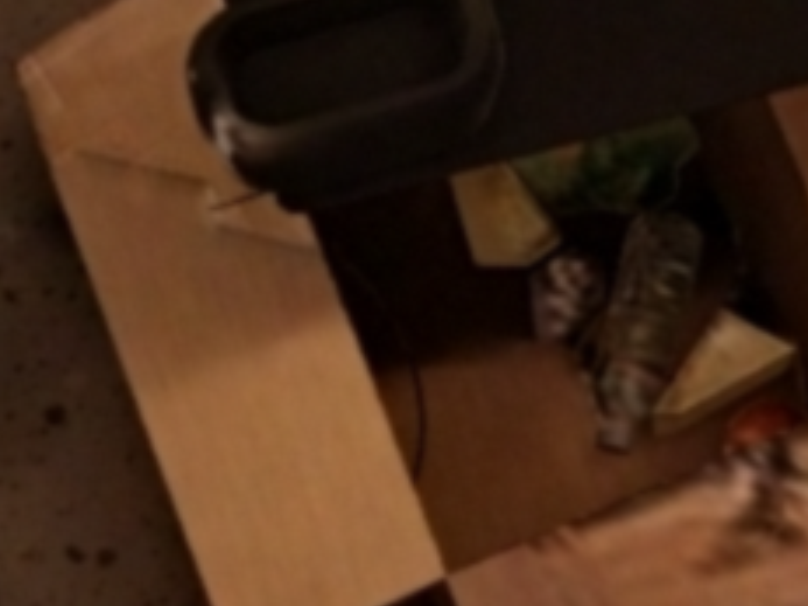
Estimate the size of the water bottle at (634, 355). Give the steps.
True span ≈ 19.7 cm
Edges: (611, 451), (670, 214)
Span in the image = √((670 - 611)² + (451 - 214)²) = 244 px
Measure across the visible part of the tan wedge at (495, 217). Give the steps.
True span ≈ 6.2 cm
Edges: (465, 227), (538, 205)
Span in the image = √((538 - 465)² + (227 - 205)²) = 76 px
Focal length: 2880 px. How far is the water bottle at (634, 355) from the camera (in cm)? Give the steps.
Depth = focal length × true span / span in the image = 2880 × 19.7 / 244 = 232.5 cm
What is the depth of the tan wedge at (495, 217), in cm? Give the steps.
Depth = focal length × true span / span in the image = 2880 × 6.2 / 76 = 234.9 cm
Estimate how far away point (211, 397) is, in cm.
206.1
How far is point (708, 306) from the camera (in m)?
2.35
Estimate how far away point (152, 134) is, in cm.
209.3
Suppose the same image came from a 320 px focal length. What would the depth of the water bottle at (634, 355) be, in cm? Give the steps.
Depth = focal length × true span / span in the image = 320 × 19.7 / 244 = 25.8 cm
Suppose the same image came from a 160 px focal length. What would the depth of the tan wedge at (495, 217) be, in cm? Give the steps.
Depth = focal length × true span / span in the image = 160 × 6.2 / 76 = 13.1 cm
